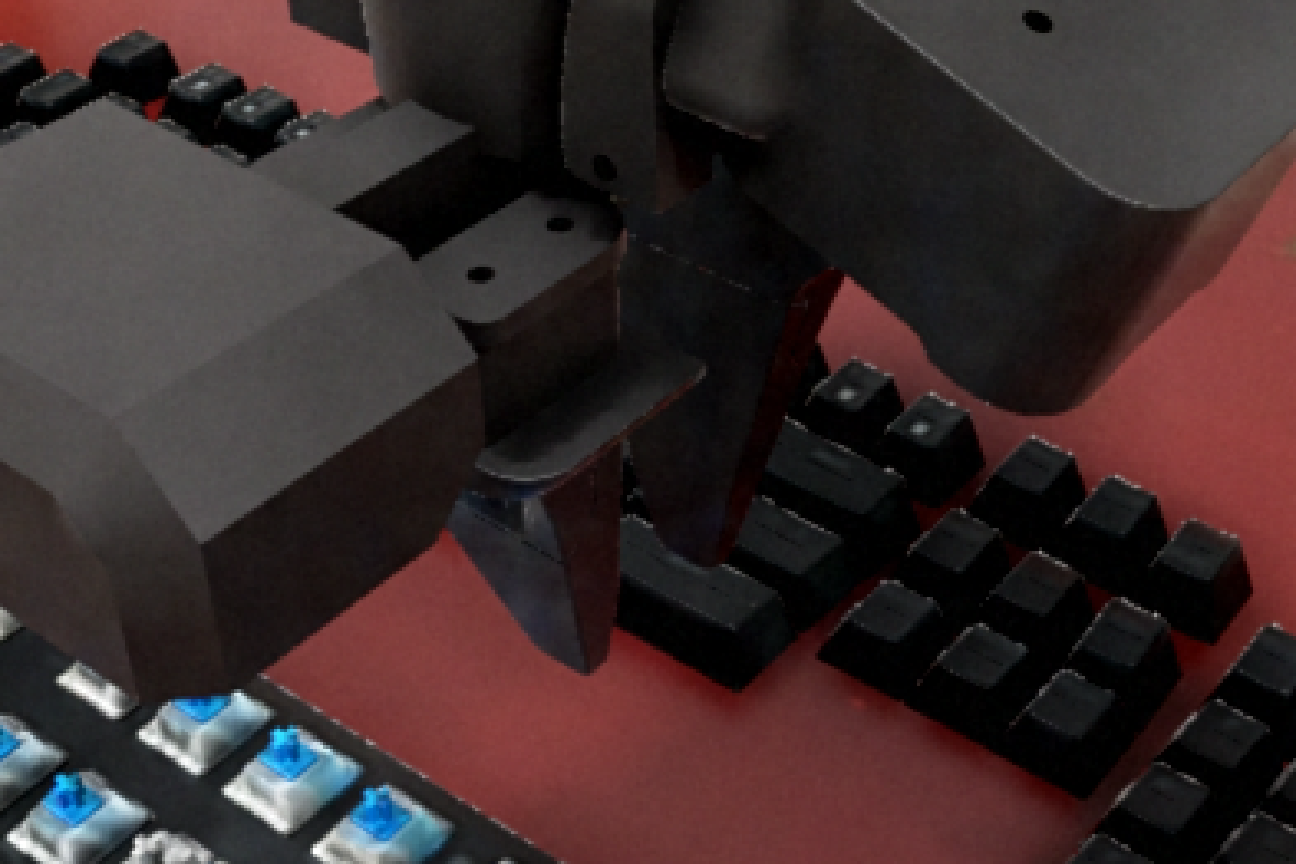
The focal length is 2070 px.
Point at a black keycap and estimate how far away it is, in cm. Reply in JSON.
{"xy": [984, 707], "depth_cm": 34.9}
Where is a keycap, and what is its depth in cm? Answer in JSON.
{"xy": [1195, 582], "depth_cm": 37.1}
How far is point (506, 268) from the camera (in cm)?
21.5
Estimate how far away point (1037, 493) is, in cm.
38.8
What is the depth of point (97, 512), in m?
0.174
